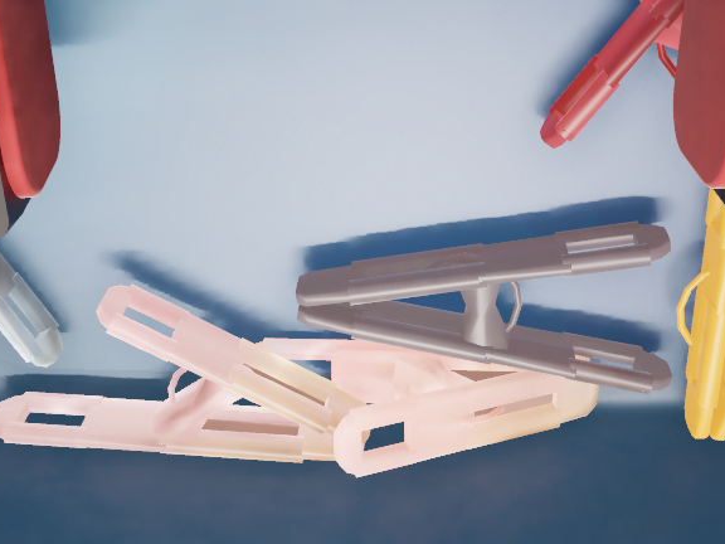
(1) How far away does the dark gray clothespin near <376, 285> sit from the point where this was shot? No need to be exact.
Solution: The depth is 0.20 meters.
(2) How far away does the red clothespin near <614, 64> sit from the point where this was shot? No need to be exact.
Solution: The depth is 0.18 meters.
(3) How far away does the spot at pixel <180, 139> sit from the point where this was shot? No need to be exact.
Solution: The depth is 0.20 meters.
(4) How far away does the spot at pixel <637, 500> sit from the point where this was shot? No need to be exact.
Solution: The depth is 0.21 meters.
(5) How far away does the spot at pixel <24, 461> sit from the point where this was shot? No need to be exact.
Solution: The depth is 0.22 meters.
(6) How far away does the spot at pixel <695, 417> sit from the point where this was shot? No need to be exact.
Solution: The depth is 0.21 meters.
